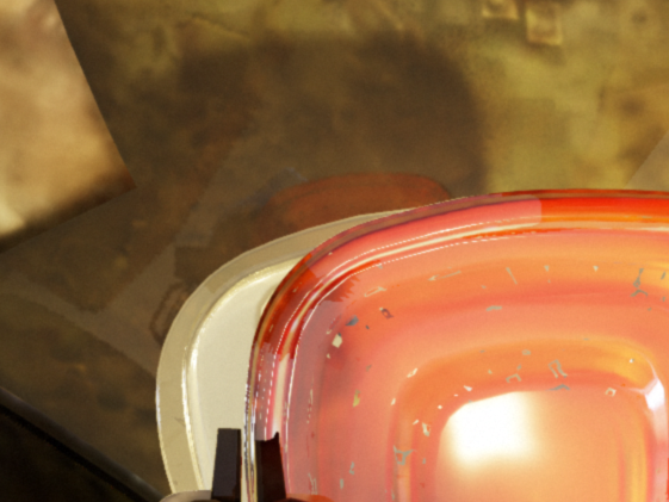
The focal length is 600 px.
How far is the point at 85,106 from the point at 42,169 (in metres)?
0.036

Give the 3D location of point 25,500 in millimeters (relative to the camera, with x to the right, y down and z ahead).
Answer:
(-131, 105, 236)

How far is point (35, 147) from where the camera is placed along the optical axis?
0.266 m

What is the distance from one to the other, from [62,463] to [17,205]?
0.406 feet

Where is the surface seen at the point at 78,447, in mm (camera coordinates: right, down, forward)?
(-127, 97, 280)

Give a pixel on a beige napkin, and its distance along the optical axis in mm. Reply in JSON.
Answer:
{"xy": [14, 156], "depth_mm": 265}

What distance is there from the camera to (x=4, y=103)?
0.859 feet

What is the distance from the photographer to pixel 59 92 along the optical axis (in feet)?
0.867

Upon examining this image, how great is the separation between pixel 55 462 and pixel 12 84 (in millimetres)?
176

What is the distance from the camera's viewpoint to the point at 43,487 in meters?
0.248

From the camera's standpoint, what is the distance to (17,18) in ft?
0.846

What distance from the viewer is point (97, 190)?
0.895 feet

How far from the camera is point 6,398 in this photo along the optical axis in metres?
0.273

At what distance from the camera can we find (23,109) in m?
0.263
